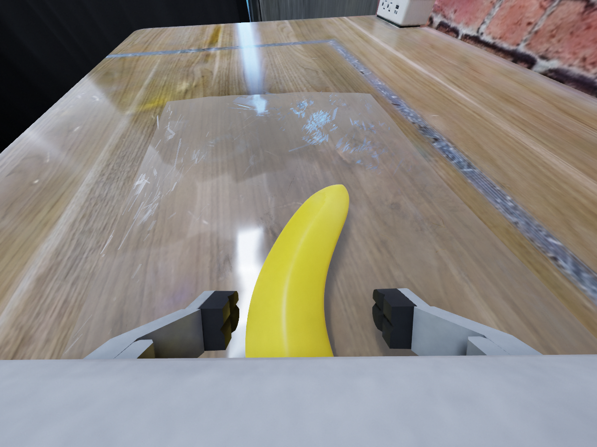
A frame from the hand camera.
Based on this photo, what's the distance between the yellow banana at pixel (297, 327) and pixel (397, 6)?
73.0 cm
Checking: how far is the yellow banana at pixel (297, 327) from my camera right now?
7.3 cm
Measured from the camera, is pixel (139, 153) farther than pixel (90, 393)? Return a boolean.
true
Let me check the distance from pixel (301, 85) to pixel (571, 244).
33.1 cm
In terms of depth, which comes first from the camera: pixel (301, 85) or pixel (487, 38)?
pixel (301, 85)
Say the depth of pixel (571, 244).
13.1 cm
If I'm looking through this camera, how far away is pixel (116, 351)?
4.8 cm
